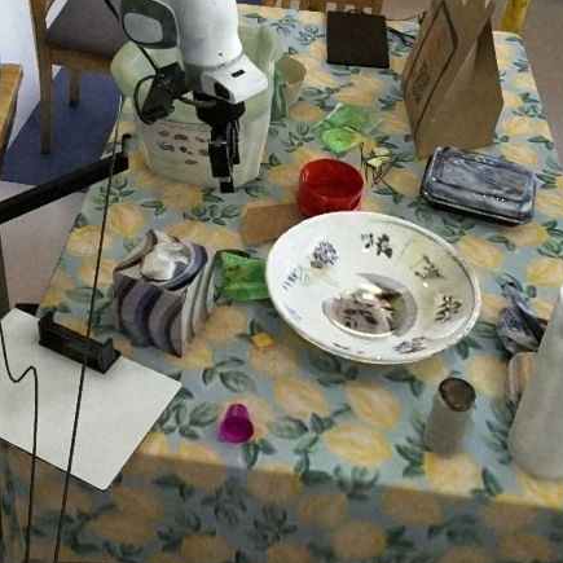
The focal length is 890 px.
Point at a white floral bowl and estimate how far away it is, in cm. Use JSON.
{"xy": [410, 285], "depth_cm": 145.4}
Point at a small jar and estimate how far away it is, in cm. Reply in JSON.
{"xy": [444, 441], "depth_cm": 118.9}
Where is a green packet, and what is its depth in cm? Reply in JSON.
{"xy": [242, 277], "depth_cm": 143.8}
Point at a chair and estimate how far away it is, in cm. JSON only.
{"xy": [79, 26], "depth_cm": 270.5}
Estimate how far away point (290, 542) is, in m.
1.26
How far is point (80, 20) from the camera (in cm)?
273.4
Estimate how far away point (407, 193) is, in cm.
167.6
